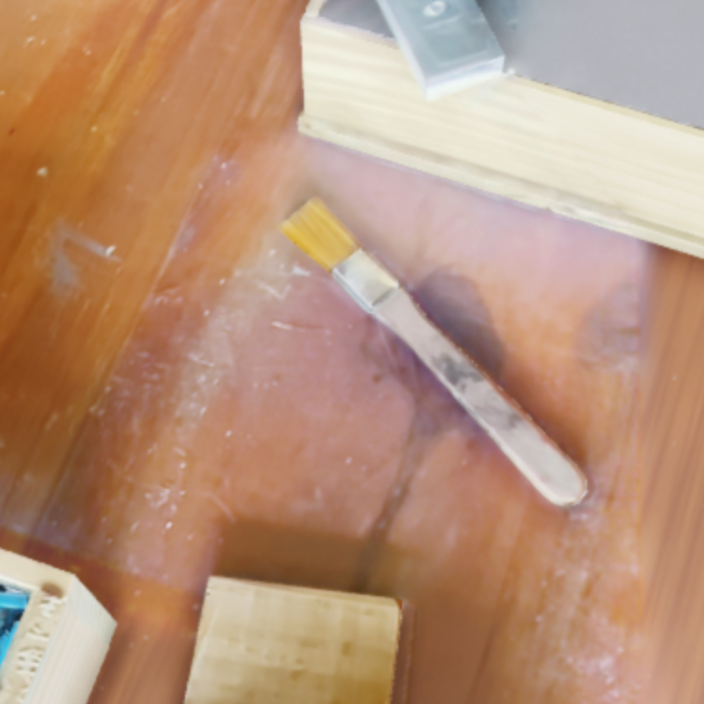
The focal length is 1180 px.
How much distance separates the camera from pixel (653, 191), in centimeters?
Answer: 37.3
How far back from the lens is the paintbrush near (486, 399), in centimeters?
Answer: 36.5
What is the depth value of the large wooden box near (512, 117), in centimeters?
Answer: 36.5
how about pixel (655, 206), is it farther than 68 cm from the camera
Reply YES or NO.
Answer: NO
Is the gap between the camera and pixel (316, 76) smaller than 83 cm? Reply YES or NO.
Answer: YES
Looking at this photo, what's the depth of pixel (644, 219), in centimeters?
Answer: 38.8
Depth estimate for pixel (591, 61), please. (in centimeters)
Answer: 35.4
If I'm looking through this camera, how far away is pixel (261, 606), in centimeters?
Answer: 33.7
